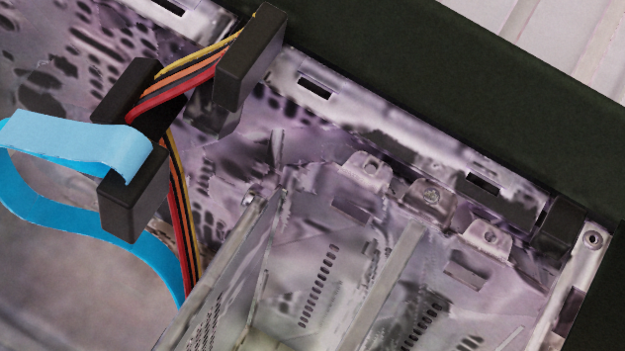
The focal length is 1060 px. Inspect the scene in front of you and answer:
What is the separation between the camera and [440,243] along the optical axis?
27.3 cm

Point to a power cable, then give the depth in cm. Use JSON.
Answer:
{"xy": [142, 100], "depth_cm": 26.6}

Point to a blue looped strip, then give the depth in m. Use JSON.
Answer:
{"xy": [74, 146], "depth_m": 0.226}

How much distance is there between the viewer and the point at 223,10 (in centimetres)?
27.4

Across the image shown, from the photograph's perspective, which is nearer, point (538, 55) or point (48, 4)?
point (48, 4)

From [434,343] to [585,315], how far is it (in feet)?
0.286

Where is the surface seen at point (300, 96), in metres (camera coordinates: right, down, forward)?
(-0.003, -0.020, 0.266)

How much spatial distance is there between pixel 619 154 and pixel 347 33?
7.7 cm

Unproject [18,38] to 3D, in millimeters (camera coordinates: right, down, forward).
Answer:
(-94, -44, 349)

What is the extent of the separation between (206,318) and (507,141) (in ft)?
0.308

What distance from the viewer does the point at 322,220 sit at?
29.8 cm

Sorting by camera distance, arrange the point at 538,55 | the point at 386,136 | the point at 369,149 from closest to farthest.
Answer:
the point at 386,136 → the point at 369,149 → the point at 538,55

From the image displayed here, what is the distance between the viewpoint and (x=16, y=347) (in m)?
0.387

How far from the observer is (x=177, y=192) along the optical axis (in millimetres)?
297

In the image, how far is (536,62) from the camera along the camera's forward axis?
27.7cm

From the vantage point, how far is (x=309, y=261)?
1.072ft

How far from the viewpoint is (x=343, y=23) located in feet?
0.899

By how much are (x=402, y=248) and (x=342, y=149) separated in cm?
4.6

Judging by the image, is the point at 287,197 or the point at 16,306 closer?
the point at 287,197
